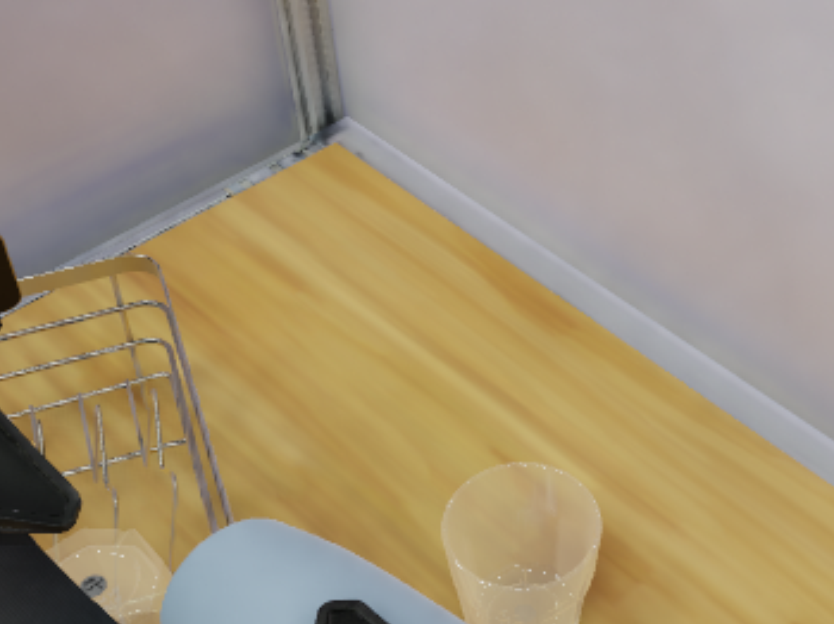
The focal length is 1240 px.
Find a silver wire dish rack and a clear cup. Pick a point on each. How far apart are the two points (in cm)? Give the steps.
Silver wire dish rack: pixel (60, 275), depth ≈ 74.7 cm
Clear cup: pixel (532, 513), depth ≈ 70.0 cm
Offset across the image ≈ 31.7 cm
Depth offset = 74.7 − 70.0 = 4.7 cm
Distance = √(offset across the image² + depth offset²) = √(31.7² + 4.7²) = 32.0 cm
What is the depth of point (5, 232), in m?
0.928
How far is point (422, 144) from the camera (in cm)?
100.6
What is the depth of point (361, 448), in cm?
80.2
